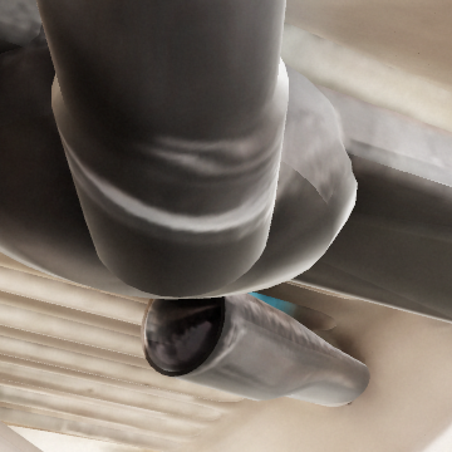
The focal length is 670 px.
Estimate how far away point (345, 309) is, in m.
0.248
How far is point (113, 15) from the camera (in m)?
0.075
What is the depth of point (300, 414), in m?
0.302
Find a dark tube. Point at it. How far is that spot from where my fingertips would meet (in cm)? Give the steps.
Where the fingertips would meet: pixel (174, 309), depth ≈ 8.5 cm
Dark tube: pixel (220, 344), depth ≈ 19.6 cm
Ahead = object depth - fingertip depth = 19.6 - 8.5 = 11.1 cm
Right of the fingertips ≈ 1.1 cm
Down from the fingertips ≈ 2.4 cm
Total distance = √(ahead² + right² + down²) = √(11.1² + 1.1² + 2.4²) = 11.4 cm
